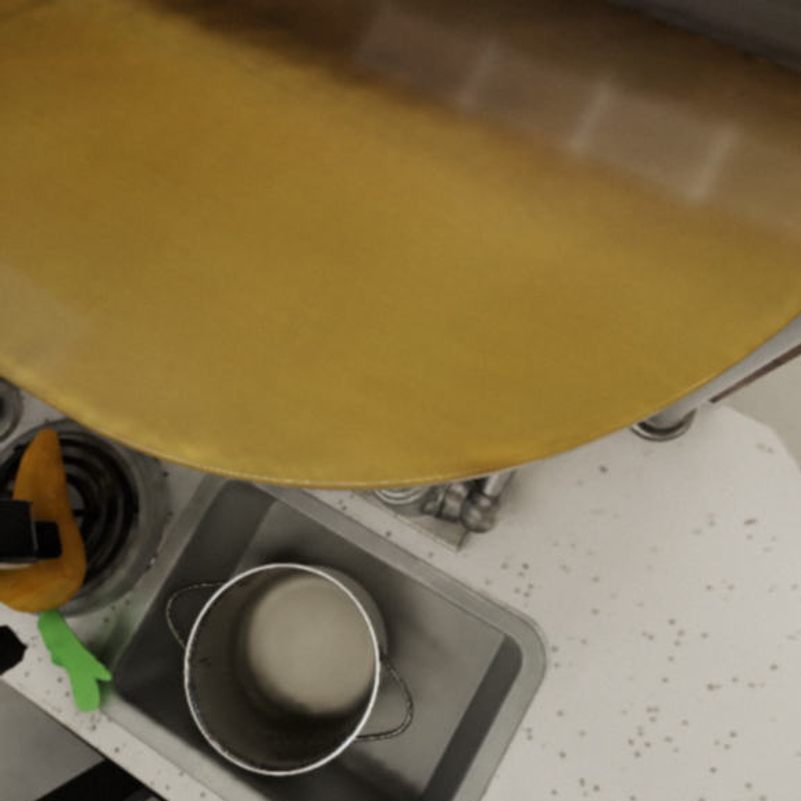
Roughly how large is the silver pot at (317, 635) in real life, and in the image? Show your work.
Real size ≈ 13.3 cm
Edge pixels: (187, 698), (385, 632)
Size in the image = √((385 - 187)² + (698 - 632)²) = 209 px
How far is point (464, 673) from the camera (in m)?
0.39
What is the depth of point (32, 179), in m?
0.12
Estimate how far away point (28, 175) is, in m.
0.12
